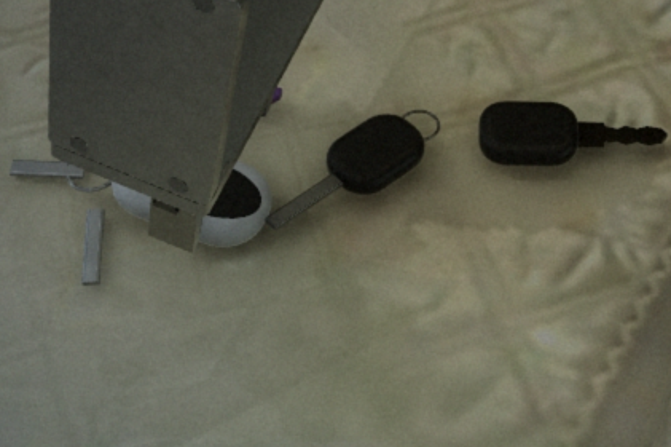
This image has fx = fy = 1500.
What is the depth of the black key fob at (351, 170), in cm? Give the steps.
Real span ≈ 2.3 cm
Edge pixels: (333, 142), (367, 194)
Apparent span = √((367 − 333)² + (194 − 142)²) = 62 px
Distance = focal length × real span / apparent span = 1500 × 2.3 / 62 = 55.6 cm
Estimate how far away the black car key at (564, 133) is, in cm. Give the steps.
Real span ≈ 6.8 cm
Edge pixels: (478, 133), (667, 133)
Apparent span = 667 − 478 = 189 px
Distance = focal length × real span / apparent span = 1500 × 6.8 / 189 = 54.0 cm
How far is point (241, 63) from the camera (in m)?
0.342
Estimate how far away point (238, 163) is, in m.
0.517
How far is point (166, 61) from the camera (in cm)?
33.7
